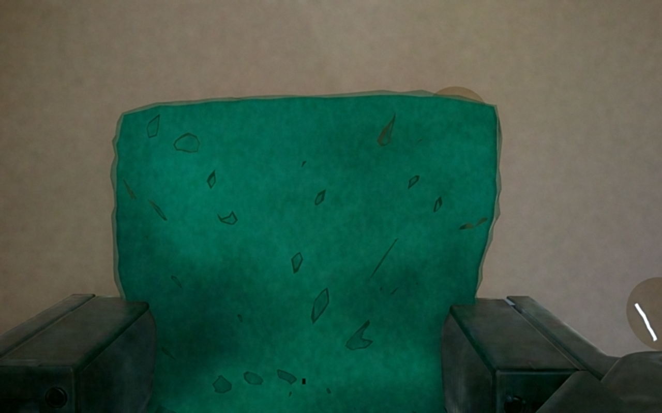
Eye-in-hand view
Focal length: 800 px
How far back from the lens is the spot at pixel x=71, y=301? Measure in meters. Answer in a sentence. The spot at pixel x=71, y=301 sits about 0.137 metres away.
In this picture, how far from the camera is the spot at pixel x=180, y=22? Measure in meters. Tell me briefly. About 0.226 metres.
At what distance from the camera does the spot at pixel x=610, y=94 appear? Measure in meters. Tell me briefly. Close to 0.220 metres.
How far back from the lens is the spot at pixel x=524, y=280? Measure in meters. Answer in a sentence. The depth is 0.203 metres.
